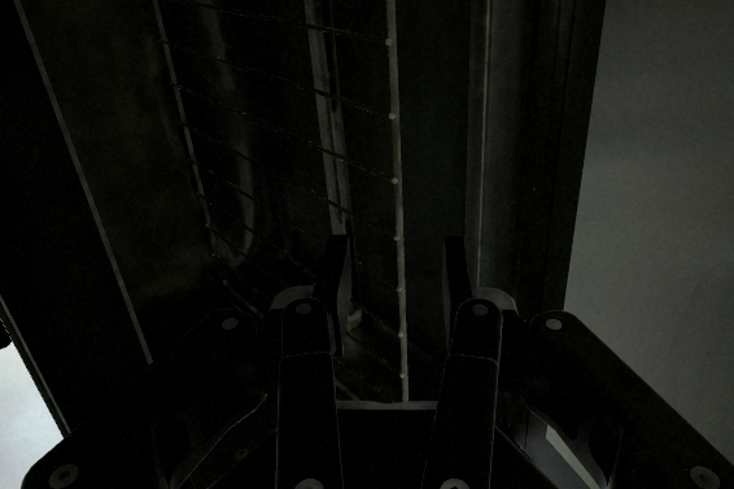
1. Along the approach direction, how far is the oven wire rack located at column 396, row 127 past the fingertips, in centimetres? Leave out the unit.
1.7
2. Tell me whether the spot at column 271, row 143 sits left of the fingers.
yes
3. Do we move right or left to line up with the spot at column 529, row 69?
right
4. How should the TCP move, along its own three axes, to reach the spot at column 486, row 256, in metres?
0.038 to the right, 0.026 down, 0.041 forward
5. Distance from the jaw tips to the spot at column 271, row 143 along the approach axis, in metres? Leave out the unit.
0.192
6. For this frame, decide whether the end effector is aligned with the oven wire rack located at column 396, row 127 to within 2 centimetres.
no
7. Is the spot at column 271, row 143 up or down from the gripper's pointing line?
down
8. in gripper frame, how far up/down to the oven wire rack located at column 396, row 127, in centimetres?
4.1 up
